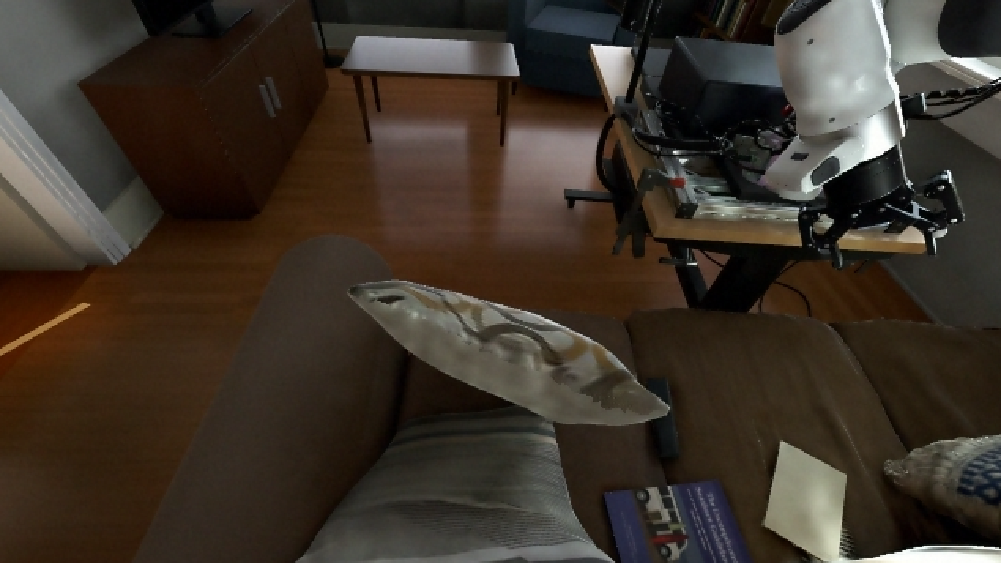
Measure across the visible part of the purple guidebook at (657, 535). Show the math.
Real size ≈ 23.2 cm
Edge pixels: (614, 542), (737, 524)
Apparent size = sqrt((737 - 614)^2 + (542 - 524)^2) = 124 px
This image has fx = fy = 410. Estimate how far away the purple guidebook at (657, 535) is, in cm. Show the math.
Depth = focal length * real size / apparent size = 410 * 23.2 / 124 = 76.7 cm
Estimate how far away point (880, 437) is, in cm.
86.7
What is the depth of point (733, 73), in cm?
97.4
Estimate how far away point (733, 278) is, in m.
1.009
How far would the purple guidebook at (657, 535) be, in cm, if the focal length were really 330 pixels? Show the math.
Depth = focal length * real size / apparent size = 330 * 23.2 / 124 = 61.7 cm
